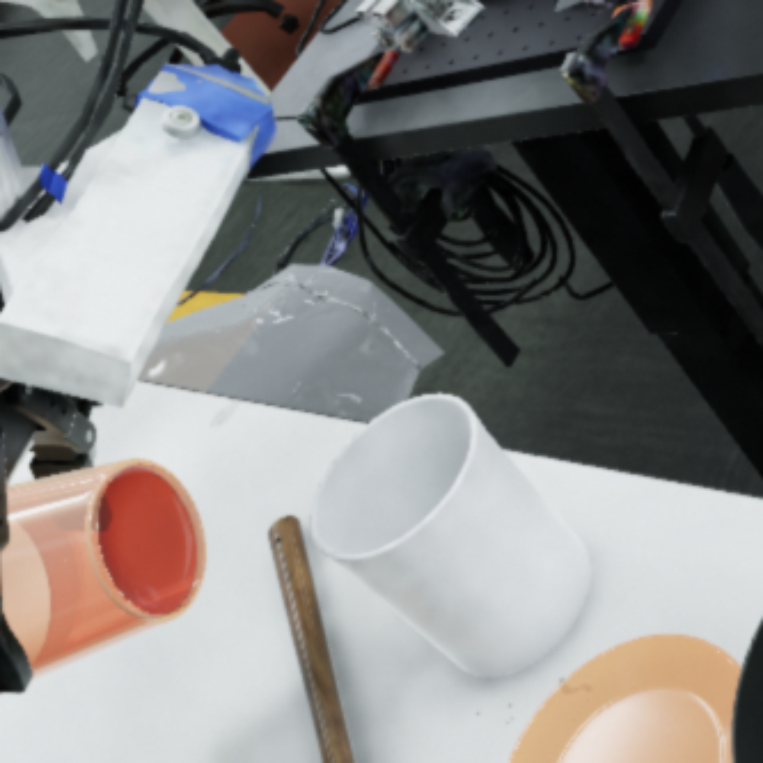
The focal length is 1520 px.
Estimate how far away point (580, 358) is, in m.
2.19
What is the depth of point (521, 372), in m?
2.24
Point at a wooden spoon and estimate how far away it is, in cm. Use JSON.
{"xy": [310, 658], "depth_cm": 60.1}
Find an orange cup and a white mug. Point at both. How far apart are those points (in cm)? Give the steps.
Orange cup: at (124, 562), depth ≈ 52.0 cm
White mug: at (420, 461), depth ≈ 57.5 cm
Gap in the image plane ≈ 9.8 cm
Depth gap = 57.5 − 52.0 = 5.5 cm
Straight-line distance = √(gap in the image plane² + depth gap²) = √(9.8² + 5.5²) = 11.2 cm
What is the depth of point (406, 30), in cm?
116.5
